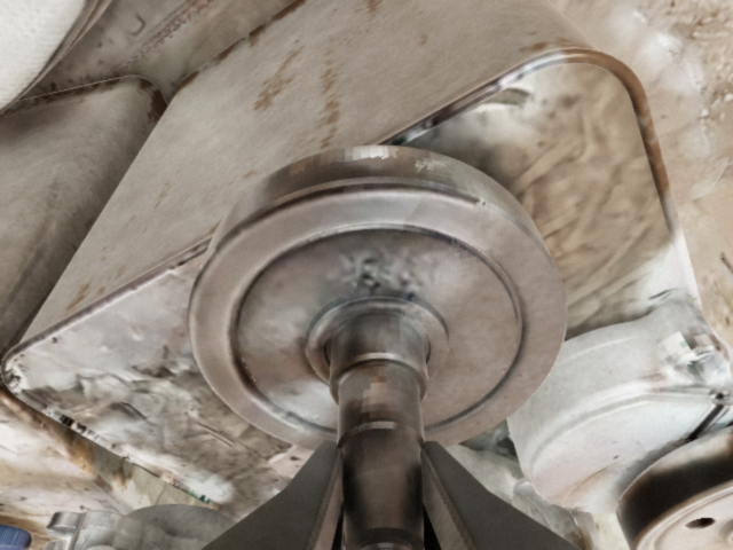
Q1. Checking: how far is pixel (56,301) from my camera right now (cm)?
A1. 20.7 cm.

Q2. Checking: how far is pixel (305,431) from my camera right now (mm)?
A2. 167 mm.

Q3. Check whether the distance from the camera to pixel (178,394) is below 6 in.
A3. Nope.

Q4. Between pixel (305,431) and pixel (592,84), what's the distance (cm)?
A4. 12.8 cm.

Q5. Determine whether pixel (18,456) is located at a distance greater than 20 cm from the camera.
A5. Yep.

